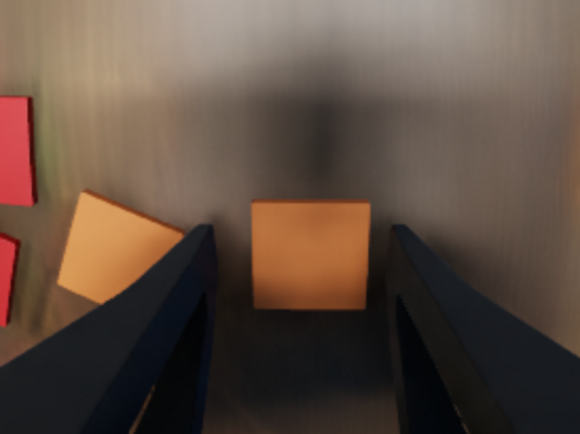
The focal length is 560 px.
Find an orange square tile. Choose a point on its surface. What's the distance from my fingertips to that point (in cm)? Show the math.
Where the fingertips would meet: at (301, 247), depth ≈ 11.7 cm
Orange square tile: at (288, 255), depth ≈ 12.1 cm
Ahead = object depth - fingertip depth = 12.1 - 11.7 = 0.4 cm
Right of the fingertips ≈ -0.3 cm
Down from the fingertips ≈ 0.3 cm
Total distance = sqrt(ahead^2 + right^2 + down^2) = sqrt(0.4^2 + (-0.3)^2 + 0.3^2) = 0.6 cm
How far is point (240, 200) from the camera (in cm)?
12.3
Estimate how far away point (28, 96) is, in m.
0.12
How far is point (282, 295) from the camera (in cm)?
12.3
